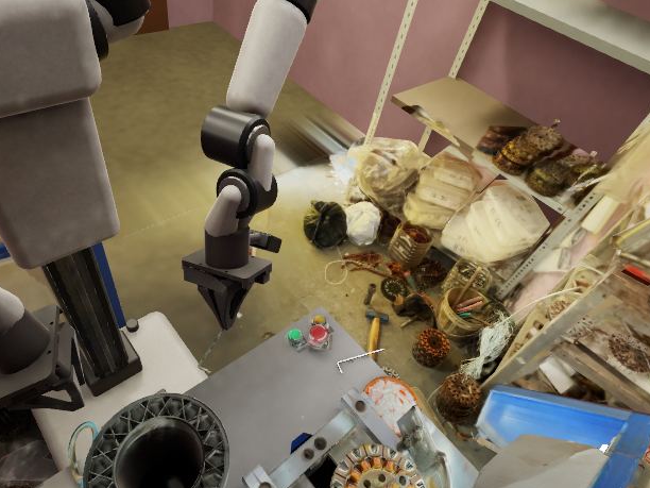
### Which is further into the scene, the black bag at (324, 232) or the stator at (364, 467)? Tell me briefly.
Looks like the black bag.

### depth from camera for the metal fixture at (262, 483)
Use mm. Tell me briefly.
Around 590 mm.

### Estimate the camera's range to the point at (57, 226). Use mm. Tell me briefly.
632 mm or so.

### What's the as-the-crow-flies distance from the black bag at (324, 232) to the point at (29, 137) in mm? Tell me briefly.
Straight line: 1589 mm.

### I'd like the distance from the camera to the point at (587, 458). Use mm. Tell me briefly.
Roughly 434 mm.

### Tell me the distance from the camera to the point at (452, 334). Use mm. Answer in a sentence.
I'd say 1855 mm.

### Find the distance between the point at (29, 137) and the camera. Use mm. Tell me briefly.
Somewhere near 521 mm.

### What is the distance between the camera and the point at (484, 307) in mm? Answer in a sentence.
I'd estimate 1871 mm.

